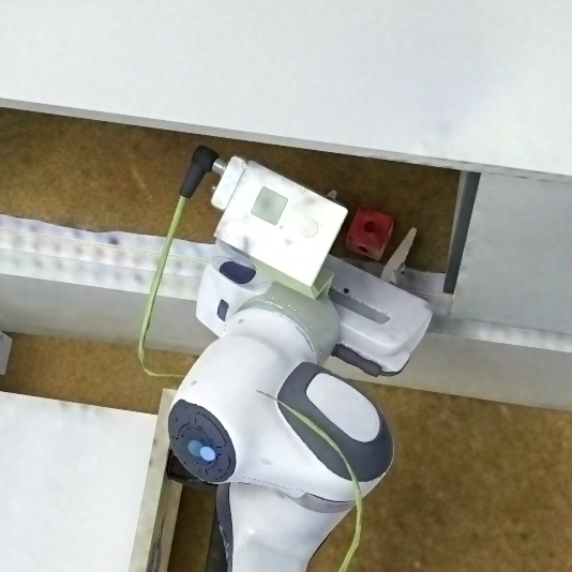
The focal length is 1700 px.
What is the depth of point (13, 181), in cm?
164.4
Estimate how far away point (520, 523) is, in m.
1.767
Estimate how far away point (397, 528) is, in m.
1.772
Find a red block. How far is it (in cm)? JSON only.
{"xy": [377, 226], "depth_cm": 158.1}
